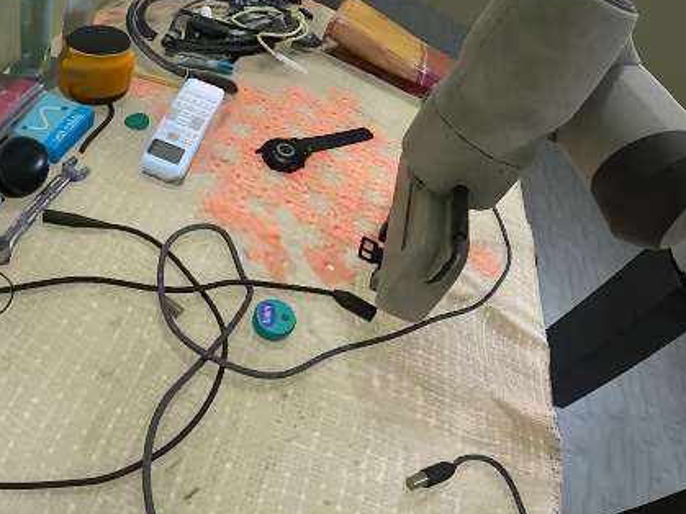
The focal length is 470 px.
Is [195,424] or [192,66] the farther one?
[192,66]

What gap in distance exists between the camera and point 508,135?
274 millimetres

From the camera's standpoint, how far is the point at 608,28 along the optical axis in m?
0.21

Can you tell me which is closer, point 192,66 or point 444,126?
point 444,126

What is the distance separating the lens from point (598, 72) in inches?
9.33

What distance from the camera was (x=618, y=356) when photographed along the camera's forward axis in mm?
880

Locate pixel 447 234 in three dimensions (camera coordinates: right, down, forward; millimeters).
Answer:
(65, -14, 287)

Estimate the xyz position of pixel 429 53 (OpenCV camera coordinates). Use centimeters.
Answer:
(14.8, -35.4, 75.3)

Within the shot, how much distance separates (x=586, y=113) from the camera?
0.28 meters

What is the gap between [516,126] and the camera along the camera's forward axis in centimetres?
26.9

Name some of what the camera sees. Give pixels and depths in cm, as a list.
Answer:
- folded checked cloth [365,35]: 67.6 cm
- blue box [63,115]: 36.3 cm
- long grey braided cable [421,480]: 29.9 cm

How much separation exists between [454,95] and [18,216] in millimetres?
329

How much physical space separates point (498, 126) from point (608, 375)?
91.1cm

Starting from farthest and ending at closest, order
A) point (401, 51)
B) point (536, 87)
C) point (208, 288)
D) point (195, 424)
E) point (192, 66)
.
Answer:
1. point (401, 51)
2. point (192, 66)
3. point (208, 288)
4. point (195, 424)
5. point (536, 87)

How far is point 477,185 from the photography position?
0.991 ft

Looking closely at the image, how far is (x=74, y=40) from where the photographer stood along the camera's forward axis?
1.218 feet

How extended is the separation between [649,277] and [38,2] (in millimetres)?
1043

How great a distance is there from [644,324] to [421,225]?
75.8cm
